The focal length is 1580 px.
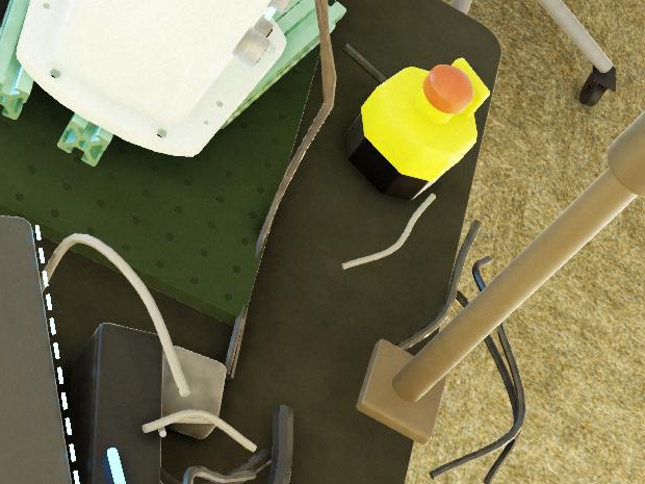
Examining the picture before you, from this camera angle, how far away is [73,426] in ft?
3.083

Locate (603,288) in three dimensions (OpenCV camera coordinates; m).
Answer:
(0.426, 0.071, 2.392)

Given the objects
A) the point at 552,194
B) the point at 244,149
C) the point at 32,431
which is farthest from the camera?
the point at 552,194

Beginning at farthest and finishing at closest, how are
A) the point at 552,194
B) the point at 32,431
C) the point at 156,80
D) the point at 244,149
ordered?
the point at 552,194
the point at 244,149
the point at 156,80
the point at 32,431

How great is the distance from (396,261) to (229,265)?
0.151 m

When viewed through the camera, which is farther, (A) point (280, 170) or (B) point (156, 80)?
(A) point (280, 170)

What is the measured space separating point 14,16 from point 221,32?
14.4 centimetres

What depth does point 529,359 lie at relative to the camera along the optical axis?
7.336 ft

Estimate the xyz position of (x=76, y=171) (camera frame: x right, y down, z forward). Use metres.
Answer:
(-0.164, -0.047, 1.050)

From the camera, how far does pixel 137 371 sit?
3.069ft

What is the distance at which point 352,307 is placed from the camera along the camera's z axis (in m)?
1.115

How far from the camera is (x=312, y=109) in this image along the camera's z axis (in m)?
1.208

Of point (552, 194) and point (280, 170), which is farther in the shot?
point (552, 194)

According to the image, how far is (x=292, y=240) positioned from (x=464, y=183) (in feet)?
0.601

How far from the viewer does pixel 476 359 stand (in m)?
2.189

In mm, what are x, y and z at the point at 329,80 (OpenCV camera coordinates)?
(4, -108, 1055)

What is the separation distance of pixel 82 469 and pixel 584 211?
325mm

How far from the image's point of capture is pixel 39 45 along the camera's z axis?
1.043m

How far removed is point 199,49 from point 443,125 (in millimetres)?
224

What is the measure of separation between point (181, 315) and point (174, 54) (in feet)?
0.561

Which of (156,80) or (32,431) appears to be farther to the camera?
(156,80)

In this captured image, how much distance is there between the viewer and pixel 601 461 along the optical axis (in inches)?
86.32

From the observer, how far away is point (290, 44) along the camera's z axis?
1173 millimetres
